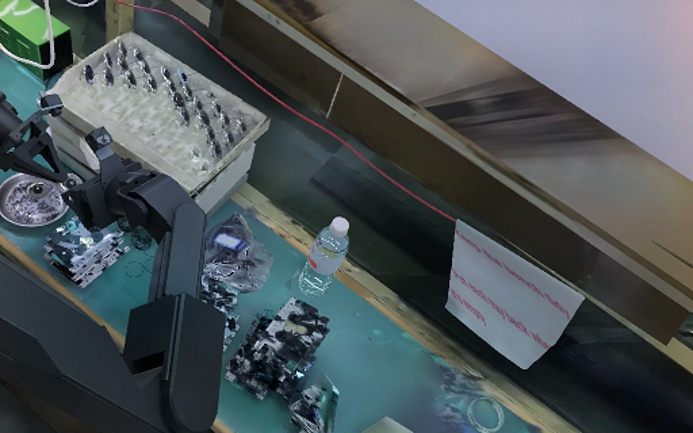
depth reading for the point at (14, 19)	1.46 m
nearer the camera, the point at (138, 207) or the point at (305, 343)	the point at (138, 207)
the point at (56, 196) depth value	1.36 m
line length the point at (302, 430) to the point at (138, 207)	0.50 m
Euclidean distance the point at (305, 343) to the point at (14, 19)	0.94 m
camera depth of the point at (114, 79)	1.35 m
measured depth of the point at (106, 107)	1.31 m
